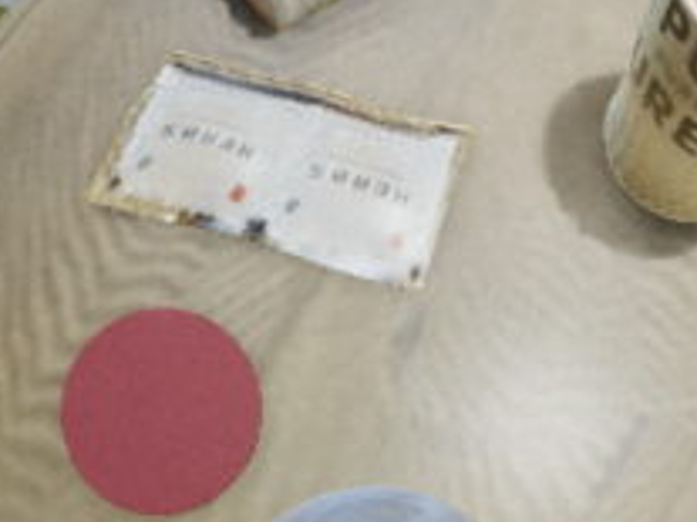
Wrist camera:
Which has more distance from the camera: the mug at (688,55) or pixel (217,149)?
My answer is pixel (217,149).

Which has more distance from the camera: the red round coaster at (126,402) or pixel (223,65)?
My answer is pixel (223,65).

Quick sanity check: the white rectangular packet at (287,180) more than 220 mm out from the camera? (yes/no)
yes

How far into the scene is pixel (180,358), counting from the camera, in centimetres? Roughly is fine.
Its depth is about 33 cm.

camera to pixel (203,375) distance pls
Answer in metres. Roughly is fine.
Pixel (203,375) sits about 0.33 m away.

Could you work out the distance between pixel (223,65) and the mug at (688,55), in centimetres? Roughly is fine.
Looks like 22 cm.

